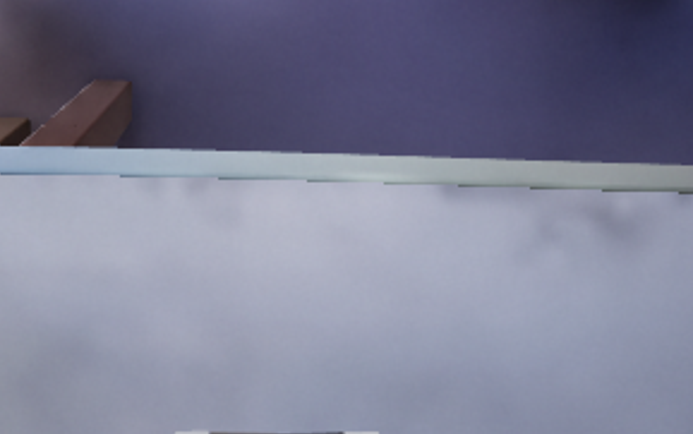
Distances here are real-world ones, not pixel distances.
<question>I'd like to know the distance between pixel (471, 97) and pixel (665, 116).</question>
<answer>19.6 cm</answer>
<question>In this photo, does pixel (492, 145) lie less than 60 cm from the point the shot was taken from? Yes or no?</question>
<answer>no</answer>
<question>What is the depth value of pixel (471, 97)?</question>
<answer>98.9 cm</answer>
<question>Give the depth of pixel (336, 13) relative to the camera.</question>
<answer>95.6 cm</answer>
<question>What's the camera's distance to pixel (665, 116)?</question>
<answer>100.8 cm</answer>
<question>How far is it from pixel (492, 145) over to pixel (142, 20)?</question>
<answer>37.3 cm</answer>
